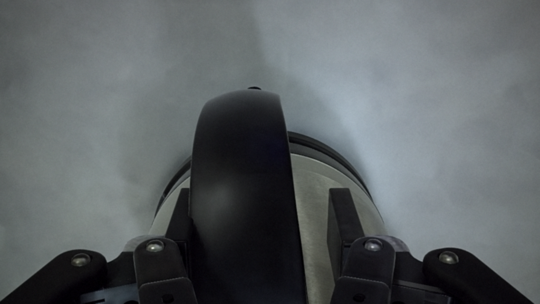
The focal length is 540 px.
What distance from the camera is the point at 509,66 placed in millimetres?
358

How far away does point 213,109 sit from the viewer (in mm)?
196

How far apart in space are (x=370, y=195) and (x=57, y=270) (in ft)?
0.885

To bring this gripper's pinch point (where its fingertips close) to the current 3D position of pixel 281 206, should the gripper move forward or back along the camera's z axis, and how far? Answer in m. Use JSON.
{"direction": "back", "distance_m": 0.027}

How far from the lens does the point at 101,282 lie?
139 mm

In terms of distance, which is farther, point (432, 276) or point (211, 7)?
point (211, 7)

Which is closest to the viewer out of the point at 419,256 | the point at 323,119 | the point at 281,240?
the point at 281,240

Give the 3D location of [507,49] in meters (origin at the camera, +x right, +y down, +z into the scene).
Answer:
(0.155, -0.067, 0.354)

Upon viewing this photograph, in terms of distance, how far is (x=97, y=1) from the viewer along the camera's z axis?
341 mm

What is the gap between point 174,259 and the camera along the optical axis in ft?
0.451

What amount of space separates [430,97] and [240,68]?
129 mm

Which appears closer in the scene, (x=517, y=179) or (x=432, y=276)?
(x=432, y=276)

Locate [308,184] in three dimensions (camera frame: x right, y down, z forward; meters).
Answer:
(0.020, 0.017, 0.288)

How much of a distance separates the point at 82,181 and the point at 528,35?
317mm

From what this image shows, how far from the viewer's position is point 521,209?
39.4cm

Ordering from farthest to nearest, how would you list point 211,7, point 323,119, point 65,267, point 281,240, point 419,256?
point 419,256, point 323,119, point 211,7, point 281,240, point 65,267

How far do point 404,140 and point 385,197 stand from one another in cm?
4.4

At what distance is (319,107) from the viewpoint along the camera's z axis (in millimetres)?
366

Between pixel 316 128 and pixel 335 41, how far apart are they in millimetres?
60

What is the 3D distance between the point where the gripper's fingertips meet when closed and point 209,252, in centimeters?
3.6

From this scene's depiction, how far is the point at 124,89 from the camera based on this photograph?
36.0cm

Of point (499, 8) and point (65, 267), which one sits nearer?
point (65, 267)

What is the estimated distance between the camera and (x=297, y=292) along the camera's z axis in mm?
162

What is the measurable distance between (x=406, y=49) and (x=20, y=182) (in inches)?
11.08

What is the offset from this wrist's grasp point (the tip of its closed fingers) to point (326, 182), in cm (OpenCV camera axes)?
(3.2, -0.4, 10.8)

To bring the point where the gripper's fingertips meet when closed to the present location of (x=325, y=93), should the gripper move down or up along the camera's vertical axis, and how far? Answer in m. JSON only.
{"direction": "up", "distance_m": 0.060}

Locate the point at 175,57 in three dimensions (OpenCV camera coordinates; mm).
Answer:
(-61, -62, 353)
